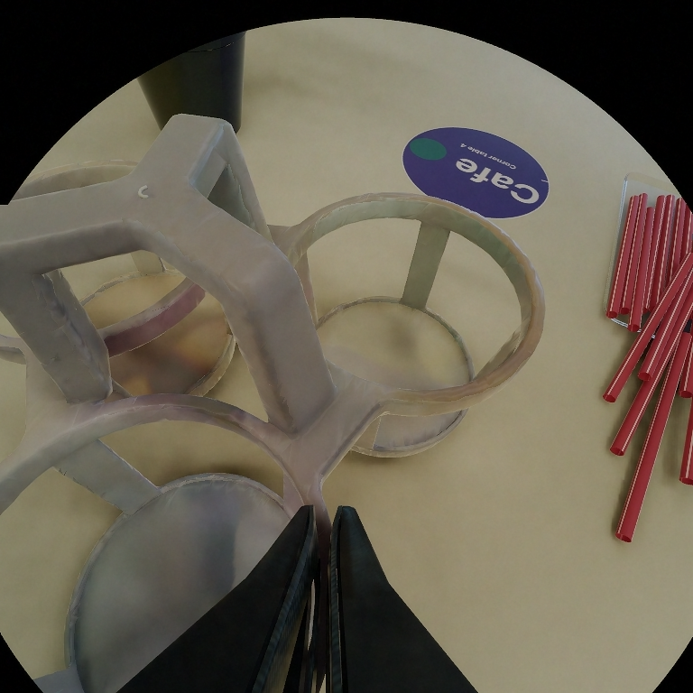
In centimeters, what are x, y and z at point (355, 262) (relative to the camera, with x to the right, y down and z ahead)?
(0.5, -5.4, 26.3)

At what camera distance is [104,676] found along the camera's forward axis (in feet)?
0.435

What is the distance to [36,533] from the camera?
0.164 m

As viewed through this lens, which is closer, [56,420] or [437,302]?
[56,420]

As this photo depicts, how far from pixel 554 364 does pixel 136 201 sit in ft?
0.739

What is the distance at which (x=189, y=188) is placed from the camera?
0.086 meters

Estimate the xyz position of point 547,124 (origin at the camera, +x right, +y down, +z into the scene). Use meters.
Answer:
(0.188, -0.208, 0.385)

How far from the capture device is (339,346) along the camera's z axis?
0.205m

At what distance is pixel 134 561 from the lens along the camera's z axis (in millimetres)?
150

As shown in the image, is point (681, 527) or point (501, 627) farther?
point (681, 527)

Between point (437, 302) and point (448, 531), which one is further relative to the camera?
point (437, 302)

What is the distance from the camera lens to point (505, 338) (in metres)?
0.242

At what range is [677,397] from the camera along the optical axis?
23.1cm

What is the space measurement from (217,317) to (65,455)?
106 millimetres

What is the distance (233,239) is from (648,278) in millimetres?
293

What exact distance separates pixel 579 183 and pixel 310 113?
0.232 m

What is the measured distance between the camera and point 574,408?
221 mm
